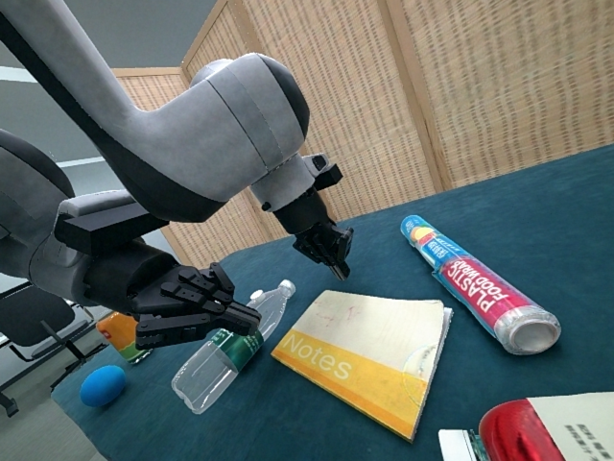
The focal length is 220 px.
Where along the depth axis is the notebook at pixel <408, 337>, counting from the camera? 25.2 centimeters
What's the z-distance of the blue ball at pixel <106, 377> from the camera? 40.6 centimeters
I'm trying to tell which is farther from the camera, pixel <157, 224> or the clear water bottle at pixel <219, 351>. the clear water bottle at pixel <219, 351>
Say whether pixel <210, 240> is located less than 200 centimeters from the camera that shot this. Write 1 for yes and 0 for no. 1
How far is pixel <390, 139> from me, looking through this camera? 85.5 centimeters
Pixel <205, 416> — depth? 28.9 centimeters
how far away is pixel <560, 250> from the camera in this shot 27.6 centimeters
